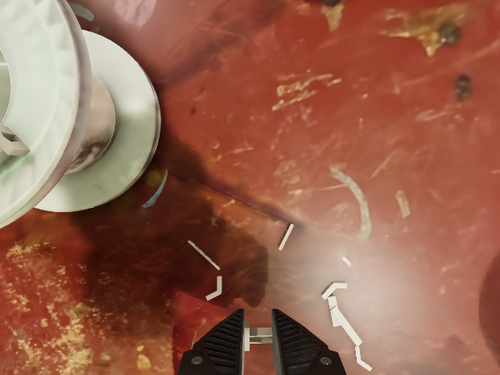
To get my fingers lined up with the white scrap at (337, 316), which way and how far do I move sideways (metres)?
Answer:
The off-center distance of the white scrap at (337, 316) from the gripper centerline is 0.060 m to the right.
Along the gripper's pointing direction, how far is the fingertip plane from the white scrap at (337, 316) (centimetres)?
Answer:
The white scrap at (337, 316) lies ahead of the gripper tips, along the gripper axis, by 2.8 cm.
